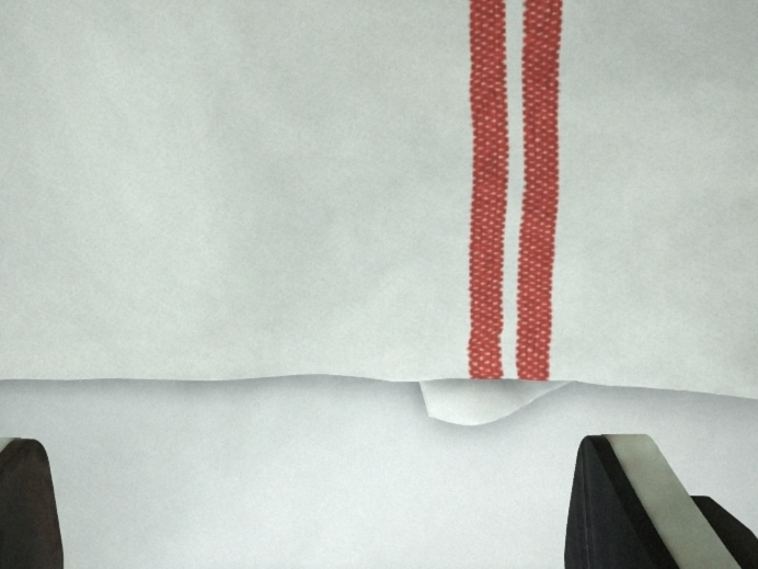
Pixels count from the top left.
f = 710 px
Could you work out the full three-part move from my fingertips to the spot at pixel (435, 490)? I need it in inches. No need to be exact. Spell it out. Right one inch / down four inches / forward six inches
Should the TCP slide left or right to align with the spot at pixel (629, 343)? Right
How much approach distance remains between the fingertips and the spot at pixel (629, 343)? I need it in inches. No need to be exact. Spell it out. Five inches
